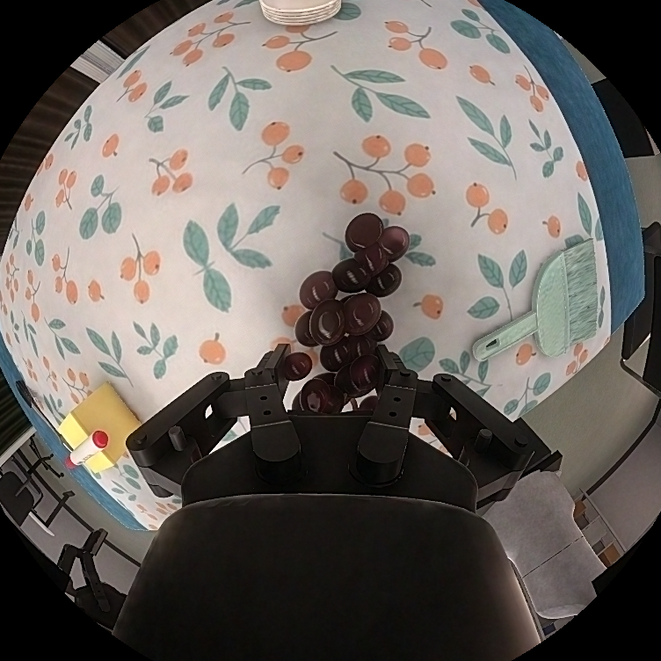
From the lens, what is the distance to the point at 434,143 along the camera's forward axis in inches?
5.94

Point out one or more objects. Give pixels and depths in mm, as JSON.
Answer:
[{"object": "red capped marker", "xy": [94, 447], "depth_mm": 140}, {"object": "green brush", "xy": [567, 306], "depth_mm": 182}]

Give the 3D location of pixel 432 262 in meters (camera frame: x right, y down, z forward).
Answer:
(0.077, -0.052, 0.182)

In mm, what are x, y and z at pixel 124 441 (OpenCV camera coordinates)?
(-224, 120, 199)

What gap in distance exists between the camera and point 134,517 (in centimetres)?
33.0

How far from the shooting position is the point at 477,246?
0.18 m

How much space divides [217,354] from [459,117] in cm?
28.7

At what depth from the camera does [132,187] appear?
154mm

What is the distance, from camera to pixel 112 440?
0.608 ft

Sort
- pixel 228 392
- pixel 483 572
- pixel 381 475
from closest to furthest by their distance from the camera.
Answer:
pixel 483 572, pixel 381 475, pixel 228 392

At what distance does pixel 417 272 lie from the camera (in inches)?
7.25

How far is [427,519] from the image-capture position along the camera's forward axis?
2.5 cm

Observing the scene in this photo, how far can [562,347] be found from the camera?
0.20 m

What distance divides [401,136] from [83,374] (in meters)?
0.42

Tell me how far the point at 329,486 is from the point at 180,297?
0.634 feet

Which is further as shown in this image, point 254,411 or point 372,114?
point 372,114

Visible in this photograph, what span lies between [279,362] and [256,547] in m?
0.11

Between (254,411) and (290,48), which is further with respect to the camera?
(290,48)
